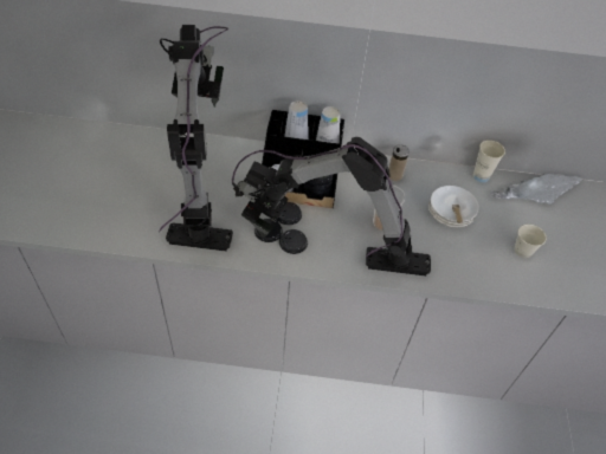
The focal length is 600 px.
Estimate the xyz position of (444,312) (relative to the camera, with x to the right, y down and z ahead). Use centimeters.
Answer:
(48.2, 29.2, 204.7)

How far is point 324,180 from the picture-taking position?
1956 millimetres

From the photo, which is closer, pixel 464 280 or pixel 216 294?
pixel 464 280

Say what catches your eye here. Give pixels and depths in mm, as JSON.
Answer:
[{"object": "small cream paper cup", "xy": [523, 241], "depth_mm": 1853}, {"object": "crumpled silvery bag", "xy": [533, 189], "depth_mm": 2093}]

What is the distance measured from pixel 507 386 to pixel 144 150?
1674mm

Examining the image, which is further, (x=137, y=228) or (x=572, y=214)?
(x=572, y=214)

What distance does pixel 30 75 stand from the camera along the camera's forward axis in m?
2.06

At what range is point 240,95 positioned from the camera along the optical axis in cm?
203.3

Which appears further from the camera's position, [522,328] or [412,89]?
[522,328]

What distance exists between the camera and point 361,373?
8.068ft

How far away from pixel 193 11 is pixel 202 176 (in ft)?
1.76

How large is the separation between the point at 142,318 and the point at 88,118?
775 millimetres

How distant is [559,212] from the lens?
2052mm

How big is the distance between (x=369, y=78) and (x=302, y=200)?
0.45 m

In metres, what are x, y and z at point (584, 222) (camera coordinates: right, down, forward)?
(0.949, -0.014, 2.028)

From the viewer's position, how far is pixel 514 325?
6.765ft

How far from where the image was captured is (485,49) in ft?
5.90

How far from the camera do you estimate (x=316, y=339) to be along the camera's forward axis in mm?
2288
